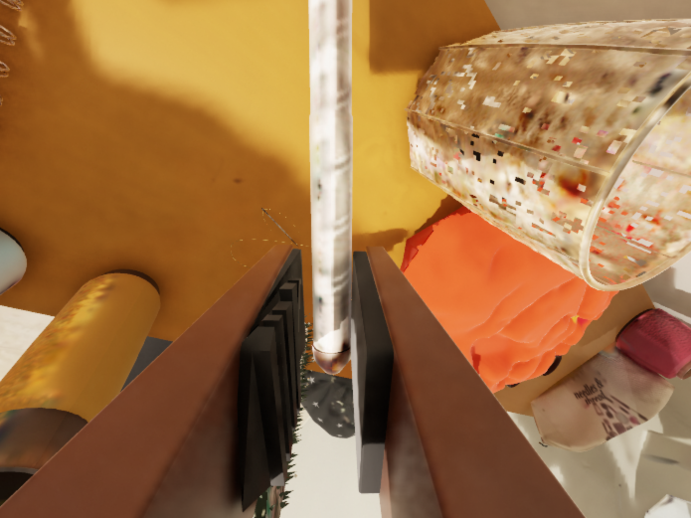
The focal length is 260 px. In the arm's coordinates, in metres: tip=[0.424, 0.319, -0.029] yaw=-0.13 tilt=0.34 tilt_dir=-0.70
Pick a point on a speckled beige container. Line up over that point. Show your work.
Speckled beige container: pixel (483, 83)
Spot straight below the gripper: (325, 287)
Offset right in the image: about 0.086 m
Offset up in the image: about 0.053 m
Image right, in the arm's axes = (cos(yaw), sin(yaw)) = (cos(-0.13), sin(-0.13)) = (0.992, -0.130)
Image up, in the arm's axes = (-sin(yaw), cos(yaw)) = (0.130, 0.992)
Move = offset right * image right + offset up * image up = 0.086 * (0.992, -0.130) + 0.053 * (0.130, 0.992) = (0.092, 0.041) m
New position = tip + move = (0.424, 0.319) + (0.092, 0.041) = (0.516, 0.360) m
Length of the move = sqrt(0.092^2 + 0.041^2) = 0.101 m
Lined up before moving (within 0.02 m)? 0.101 >= 0.02, so no
